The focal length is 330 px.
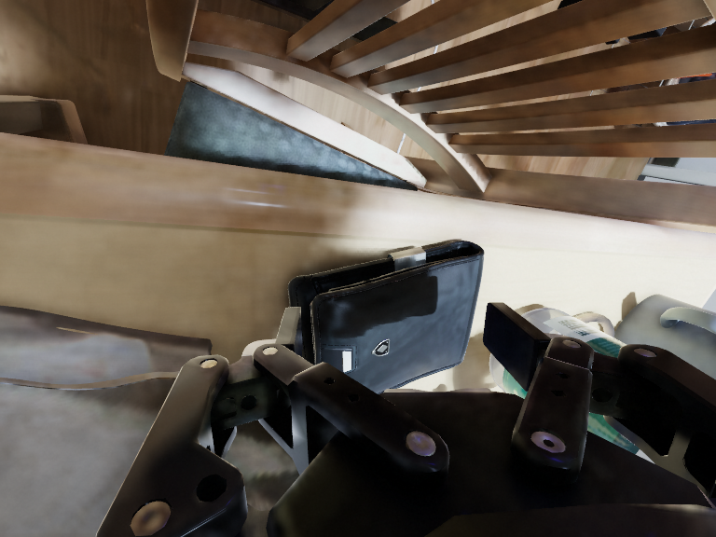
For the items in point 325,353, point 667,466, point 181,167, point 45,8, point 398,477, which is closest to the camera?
point 398,477

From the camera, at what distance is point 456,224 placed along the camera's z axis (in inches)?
8.14

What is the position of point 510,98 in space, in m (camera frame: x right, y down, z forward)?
(0.119, -0.137, 0.282)

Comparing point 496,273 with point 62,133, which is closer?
point 496,273

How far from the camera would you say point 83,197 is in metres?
0.11

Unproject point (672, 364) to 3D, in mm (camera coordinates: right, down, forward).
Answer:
(90, 28, 106)

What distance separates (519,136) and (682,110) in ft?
0.46

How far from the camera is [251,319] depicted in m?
0.17

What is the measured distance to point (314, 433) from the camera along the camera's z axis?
9.0 centimetres

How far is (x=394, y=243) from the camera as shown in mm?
191

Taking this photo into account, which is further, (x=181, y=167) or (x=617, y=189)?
(x=617, y=189)

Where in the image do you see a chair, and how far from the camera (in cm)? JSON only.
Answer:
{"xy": [226, 108], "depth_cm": 39.8}

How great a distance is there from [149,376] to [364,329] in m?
0.10

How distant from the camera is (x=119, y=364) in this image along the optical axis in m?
0.14

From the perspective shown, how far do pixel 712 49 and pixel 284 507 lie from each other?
263 mm

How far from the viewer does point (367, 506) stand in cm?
6.1

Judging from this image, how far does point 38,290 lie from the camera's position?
4.67 inches

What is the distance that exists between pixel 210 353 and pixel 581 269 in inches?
11.39
